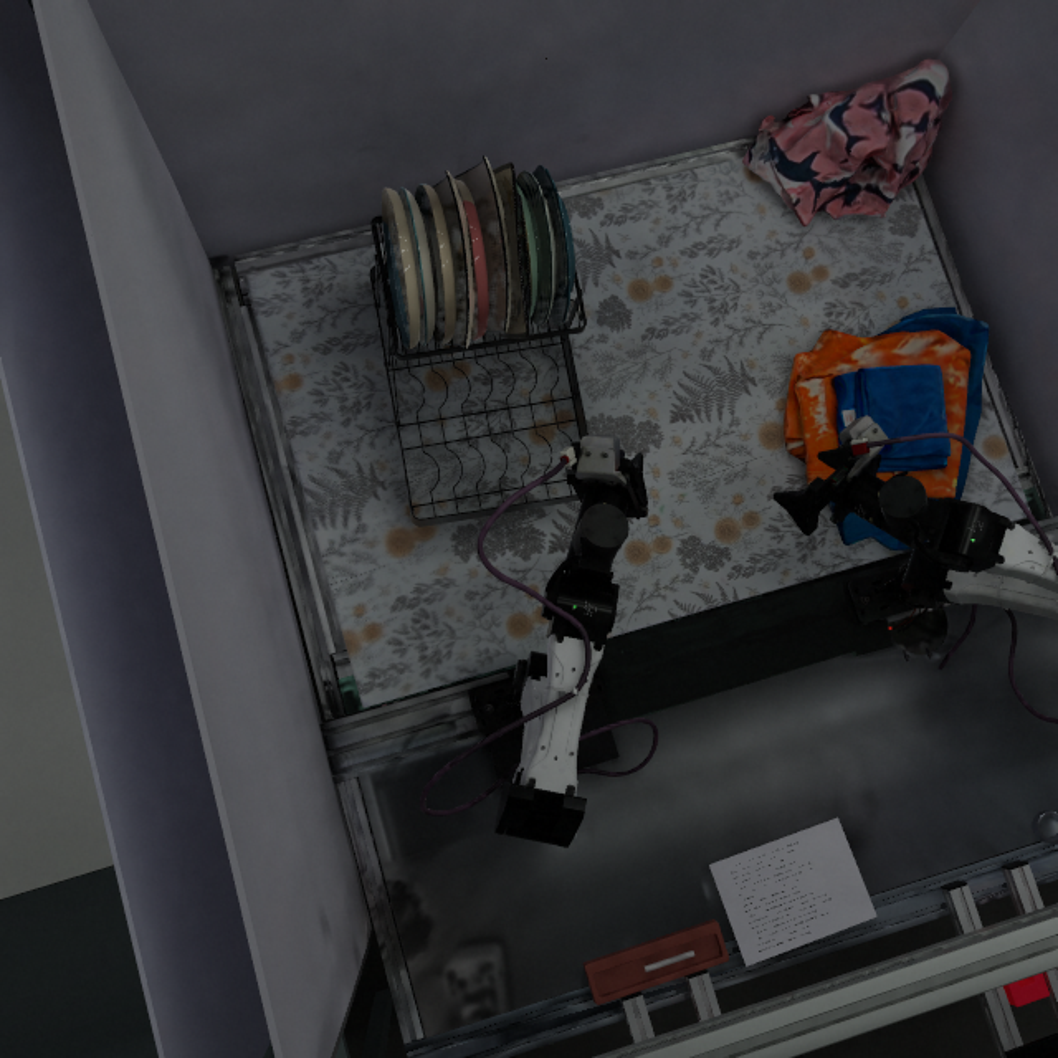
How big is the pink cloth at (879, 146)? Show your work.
Real size ~ 29.7 cm
Edges: (765, 181), (942, 127)
Apparent size = sqrt((942 - 765)**2 + (181 - 127)**2) = 185 px
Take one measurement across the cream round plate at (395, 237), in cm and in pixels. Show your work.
Real size ~ 20.1 cm
Edges: (391, 188), (411, 348)
Apparent size = sqrt((411 - 391)**2 + (348 - 188)**2) = 161 px
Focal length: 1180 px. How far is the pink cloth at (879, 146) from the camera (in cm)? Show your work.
Distance from the camera = focal length * real size / apparent size = 1180 * 29.7 / 185 = 189.4 cm
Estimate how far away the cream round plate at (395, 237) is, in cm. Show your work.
Distance from the camera = focal length * real size / apparent size = 1180 * 20.1 / 161 = 147.3 cm
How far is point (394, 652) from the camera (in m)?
1.76
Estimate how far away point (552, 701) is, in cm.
135.7
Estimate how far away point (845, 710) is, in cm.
180.4
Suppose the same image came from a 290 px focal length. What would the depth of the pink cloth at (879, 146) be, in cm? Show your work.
Distance from the camera = focal length * real size / apparent size = 290 * 29.7 / 185 = 46.6 cm
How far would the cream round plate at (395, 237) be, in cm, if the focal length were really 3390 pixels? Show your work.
Distance from the camera = focal length * real size / apparent size = 3390 * 20.1 / 161 = 423.2 cm
